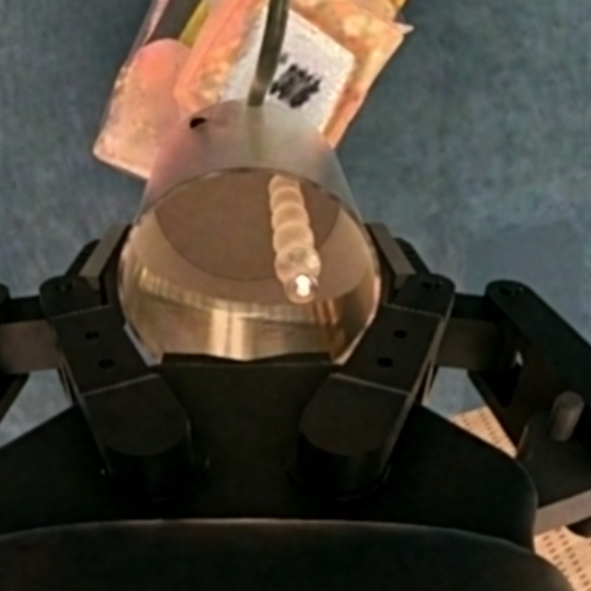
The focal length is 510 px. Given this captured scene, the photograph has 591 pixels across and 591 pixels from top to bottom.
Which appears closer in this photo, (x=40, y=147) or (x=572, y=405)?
(x=572, y=405)

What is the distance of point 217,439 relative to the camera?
75 mm

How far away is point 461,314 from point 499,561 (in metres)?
0.08

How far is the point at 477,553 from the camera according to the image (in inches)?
1.36

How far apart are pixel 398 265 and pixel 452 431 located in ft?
0.19

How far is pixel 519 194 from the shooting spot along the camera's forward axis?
313 mm

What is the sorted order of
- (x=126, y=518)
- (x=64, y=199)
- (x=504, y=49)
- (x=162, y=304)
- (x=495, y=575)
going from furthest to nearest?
1. (x=64, y=199)
2. (x=504, y=49)
3. (x=162, y=304)
4. (x=126, y=518)
5. (x=495, y=575)

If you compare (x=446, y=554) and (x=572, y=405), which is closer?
(x=446, y=554)

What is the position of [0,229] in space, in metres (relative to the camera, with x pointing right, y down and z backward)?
(-0.195, -0.035, -0.299)

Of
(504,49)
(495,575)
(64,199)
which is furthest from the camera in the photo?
(64,199)

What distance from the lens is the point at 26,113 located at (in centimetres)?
26.4

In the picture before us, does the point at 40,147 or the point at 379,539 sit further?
the point at 40,147

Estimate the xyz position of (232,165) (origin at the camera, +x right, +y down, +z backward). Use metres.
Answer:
(-0.014, -0.030, -0.113)

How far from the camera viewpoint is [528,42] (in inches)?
10.42

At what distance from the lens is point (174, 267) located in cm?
18.7

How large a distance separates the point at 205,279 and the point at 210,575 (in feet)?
0.57

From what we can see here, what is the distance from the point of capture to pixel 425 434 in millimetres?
76

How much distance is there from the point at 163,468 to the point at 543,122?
0.32 metres

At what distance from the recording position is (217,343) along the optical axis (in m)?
0.16

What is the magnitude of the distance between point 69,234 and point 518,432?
28.6cm

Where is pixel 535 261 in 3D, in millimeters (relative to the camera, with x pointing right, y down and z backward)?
(170, -16, -339)

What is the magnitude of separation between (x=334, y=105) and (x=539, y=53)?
6.53 inches

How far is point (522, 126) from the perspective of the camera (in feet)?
0.95
